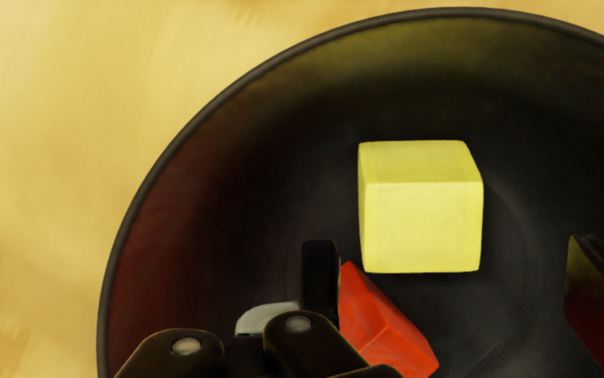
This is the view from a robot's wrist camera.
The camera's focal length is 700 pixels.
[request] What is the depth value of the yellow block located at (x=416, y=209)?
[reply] The camera is separated from the yellow block located at (x=416, y=209) by 19.8 cm.
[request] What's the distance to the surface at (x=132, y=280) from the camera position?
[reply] Relative to the camera, the surface at (x=132, y=280) sits at a depth of 18.2 cm.
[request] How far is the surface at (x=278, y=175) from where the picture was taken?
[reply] Relative to the camera, the surface at (x=278, y=175) sits at a depth of 22.2 cm.
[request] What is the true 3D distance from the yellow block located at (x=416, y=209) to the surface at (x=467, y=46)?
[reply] The vector from the yellow block located at (x=416, y=209) to the surface at (x=467, y=46) has a length of 4.7 cm.
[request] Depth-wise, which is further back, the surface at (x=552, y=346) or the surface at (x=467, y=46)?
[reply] Depth comparison of the surface at (x=552, y=346) and the surface at (x=467, y=46): the farther is the surface at (x=552, y=346).
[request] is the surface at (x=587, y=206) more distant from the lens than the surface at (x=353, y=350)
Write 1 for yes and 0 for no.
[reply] 1
